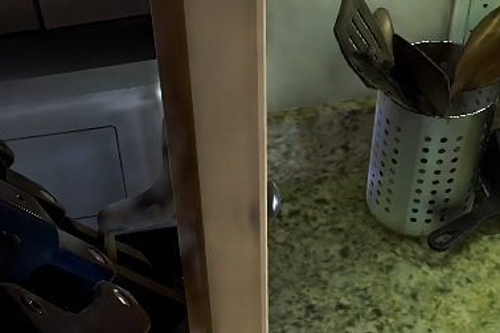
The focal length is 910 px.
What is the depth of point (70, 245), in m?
0.195
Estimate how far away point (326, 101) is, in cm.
103.4
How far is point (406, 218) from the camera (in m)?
1.003
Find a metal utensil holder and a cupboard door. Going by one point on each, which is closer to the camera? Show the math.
Metal utensil holder: at (418, 218), depth ≈ 99.7 cm
Cupboard door: at (200, 95), depth ≈ 15.3 cm
Depths: 15.3 < 99.7
Answer: cupboard door
